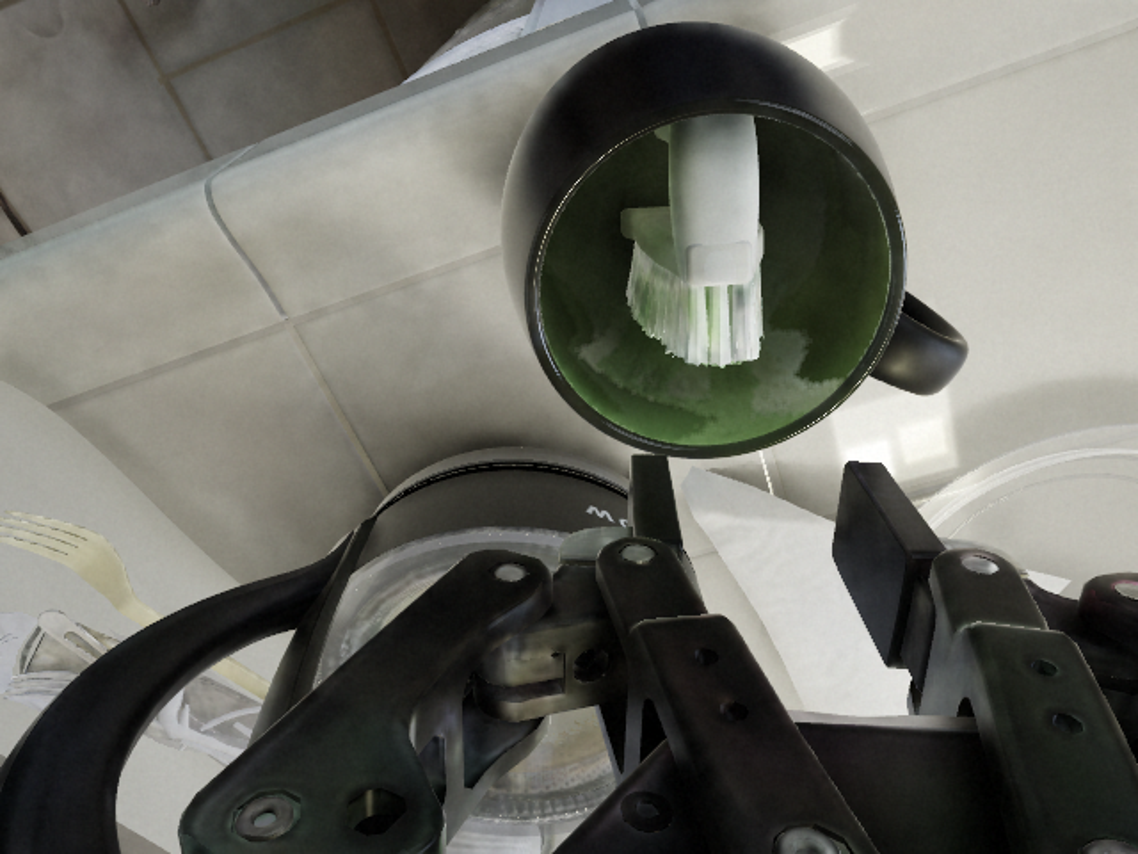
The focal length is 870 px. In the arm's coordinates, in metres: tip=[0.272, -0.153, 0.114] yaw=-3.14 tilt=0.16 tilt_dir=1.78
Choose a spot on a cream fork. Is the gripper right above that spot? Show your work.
Cream fork: at (95, 552)
Where the gripper would land: (697, 320)
Offset right in the image ≈ -0.236 m
Offset up in the image ≈ -0.140 m
Image right, in the arm's axes = (cos(yaw), sin(yaw)) = (cos(-3.14), sin(-3.14)) = (-1.000, -0.002)
Image up, in the arm's axes = (-sin(yaw), cos(yaw)) = (0.002, -1.000)
Move = offset right × image right + offset up × image up = -0.236 × (-1.000, -0.002) + (-0.140) × (0.002, -1.000) = (0.236, 0.140) m
New position = tip + move = (0.272, -0.153) + (0.236, 0.140) = (0.508, -0.013) m
Length of the move = √(0.236² + 0.140²) = 0.274 m
Lined up (within 0.02 m)? 0.274 ≥ 0.02, so no
